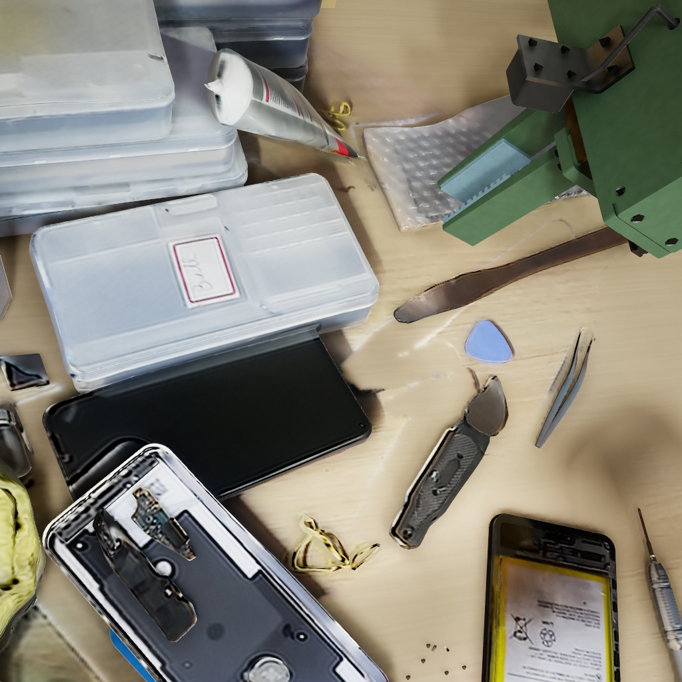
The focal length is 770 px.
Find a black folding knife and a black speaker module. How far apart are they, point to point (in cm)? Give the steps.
Black folding knife: at (459, 459), depth ≈ 44.4 cm
Black speaker module: at (167, 595), depth ≈ 36.5 cm
Offset across the image ≈ 15.9 cm
Depth offset = 44.4 − 36.5 = 7.9 cm
Straight-line distance = √(offset across the image² + depth offset²) = √(15.9² + 7.9²) = 17.8 cm
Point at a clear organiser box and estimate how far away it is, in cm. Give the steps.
Location: (302, 260)
Edge pixels: (49, 313), (354, 236)
Apparent size = √((354 − 49)² + (313 − 236)²) = 315 px
Real size ≈ 18.1 cm
Depth = focal length × real size / apparent size = 770 × 18.1 / 315 = 44.2 cm
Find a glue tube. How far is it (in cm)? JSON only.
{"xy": [263, 113], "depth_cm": 44.4}
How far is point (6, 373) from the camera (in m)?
0.42
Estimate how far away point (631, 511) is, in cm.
45.8
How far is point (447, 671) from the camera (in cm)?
39.1
